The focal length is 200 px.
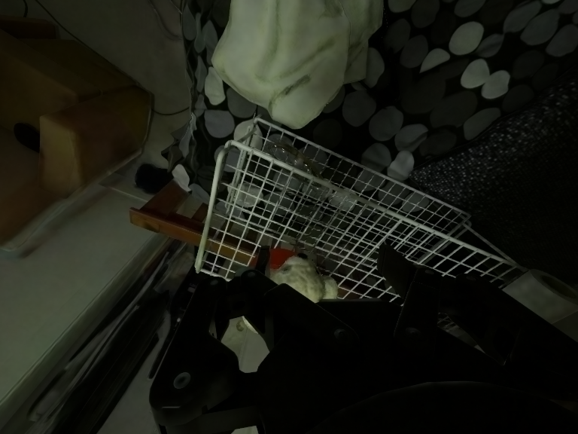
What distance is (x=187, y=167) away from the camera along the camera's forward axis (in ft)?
2.303

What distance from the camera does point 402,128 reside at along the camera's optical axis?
1.684 ft

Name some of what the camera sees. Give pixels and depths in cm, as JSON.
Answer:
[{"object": "white wire shelf rack", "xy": [295, 136], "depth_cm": 40.4}]

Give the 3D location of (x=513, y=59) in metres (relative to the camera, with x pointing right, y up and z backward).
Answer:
(0.458, 0.320, -0.410)

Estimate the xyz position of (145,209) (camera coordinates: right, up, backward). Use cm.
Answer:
(-44.8, 2.2, -62.9)

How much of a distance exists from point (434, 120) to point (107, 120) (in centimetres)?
129.7

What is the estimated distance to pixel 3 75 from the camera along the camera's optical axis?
844 millimetres

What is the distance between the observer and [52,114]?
801 mm

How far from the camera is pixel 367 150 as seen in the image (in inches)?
21.22

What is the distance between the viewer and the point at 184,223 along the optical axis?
2.173 feet

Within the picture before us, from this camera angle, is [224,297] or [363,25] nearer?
[224,297]

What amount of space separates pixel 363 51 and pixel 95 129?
1126mm

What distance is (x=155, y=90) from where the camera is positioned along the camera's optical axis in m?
1.226

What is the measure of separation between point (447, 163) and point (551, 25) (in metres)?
0.279

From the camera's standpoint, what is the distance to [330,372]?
62 millimetres

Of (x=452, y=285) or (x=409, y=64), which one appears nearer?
(x=452, y=285)

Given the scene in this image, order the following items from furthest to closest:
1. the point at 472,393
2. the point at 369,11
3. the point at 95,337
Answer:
the point at 95,337, the point at 369,11, the point at 472,393

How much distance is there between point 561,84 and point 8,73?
5.864 feet
